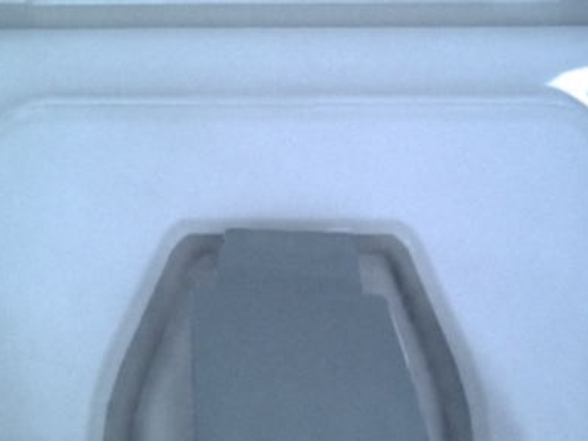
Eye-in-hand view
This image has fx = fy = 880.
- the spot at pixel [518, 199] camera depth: 4.7 in.
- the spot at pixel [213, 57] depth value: 5.2 in.
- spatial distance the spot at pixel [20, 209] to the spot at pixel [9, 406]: 1.1 in.
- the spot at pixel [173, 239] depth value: 4.9 in.
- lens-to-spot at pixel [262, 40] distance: 5.2 in.
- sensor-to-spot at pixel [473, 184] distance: 4.8 in.
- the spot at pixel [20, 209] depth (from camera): 4.9 in.
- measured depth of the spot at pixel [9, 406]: 4.8 in.
